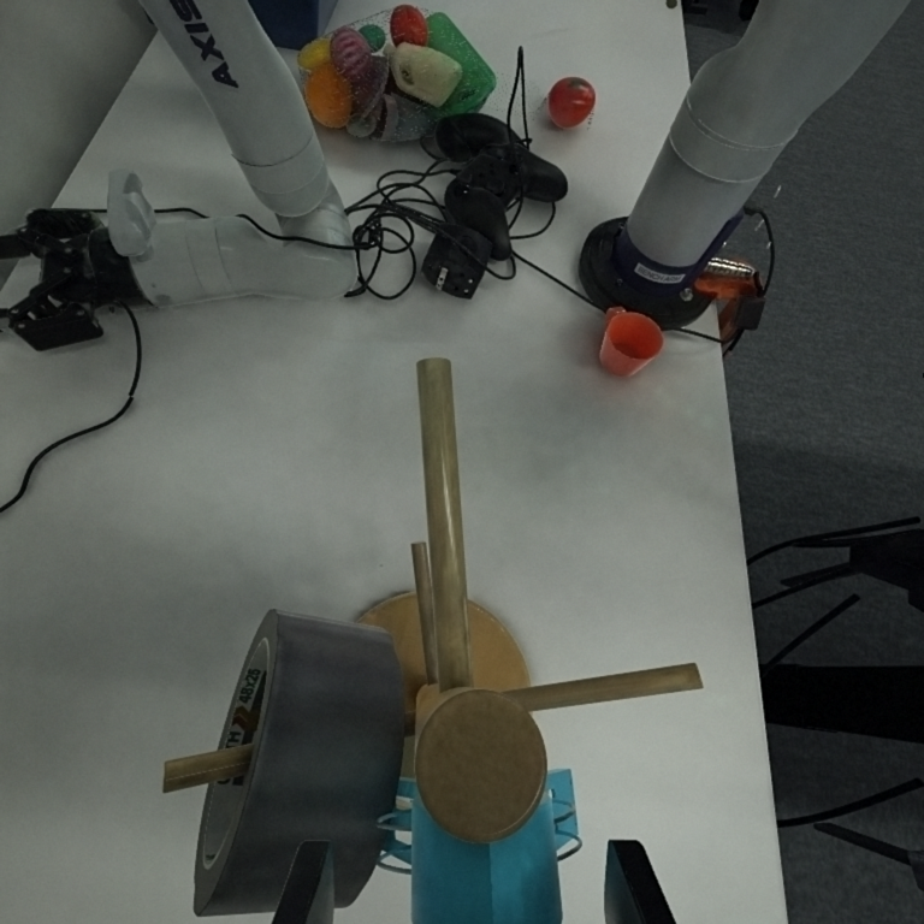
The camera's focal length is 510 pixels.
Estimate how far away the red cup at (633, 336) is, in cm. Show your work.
Real size ≈ 6.5 cm
Opposite edges: (627, 376), (637, 313)
Size in the image = √((637 - 627)² + (376 - 313)²) = 64 px
Depth = focal length × real size / size in the image = 510 × 6.5 / 64 = 51.8 cm
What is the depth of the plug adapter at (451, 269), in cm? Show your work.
Real size ≈ 6.4 cm
Opposite edges: (427, 252), (477, 288)
Size in the image = √((477 - 427)² + (288 - 252)²) = 62 px
Depth = focal length × real size / size in the image = 510 × 6.4 / 62 = 52.6 cm
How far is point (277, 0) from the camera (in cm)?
65.8
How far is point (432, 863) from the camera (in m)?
0.104
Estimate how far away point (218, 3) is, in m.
0.301
